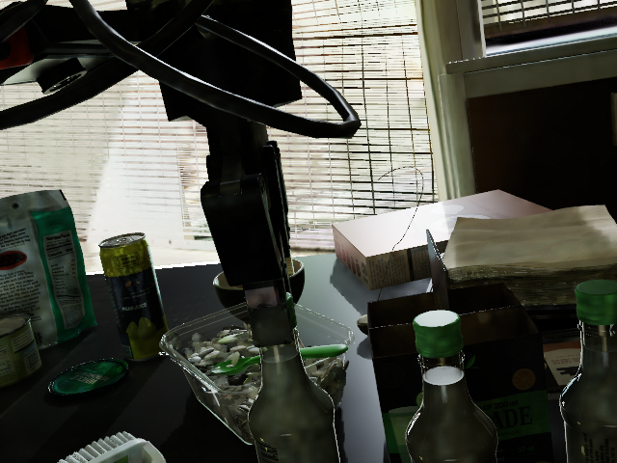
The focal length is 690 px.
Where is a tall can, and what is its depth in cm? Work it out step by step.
Position in the image: (133, 284)
Endpoints: (120, 235), (150, 358)
Apparent span = sqrt((150 - 120)^2 + (358 - 235)^2) = 127 px
Actual span: about 14.9 cm
Depth = focal length * actual span / apparent span = 690 * 14.9 / 127 = 81.0 cm
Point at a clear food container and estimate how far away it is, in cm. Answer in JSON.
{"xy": [217, 323], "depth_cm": 72.0}
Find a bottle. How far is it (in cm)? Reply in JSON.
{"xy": [446, 408], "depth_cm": 37.0}
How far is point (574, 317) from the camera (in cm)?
70.2
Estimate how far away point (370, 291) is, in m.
0.92
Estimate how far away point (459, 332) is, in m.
0.37
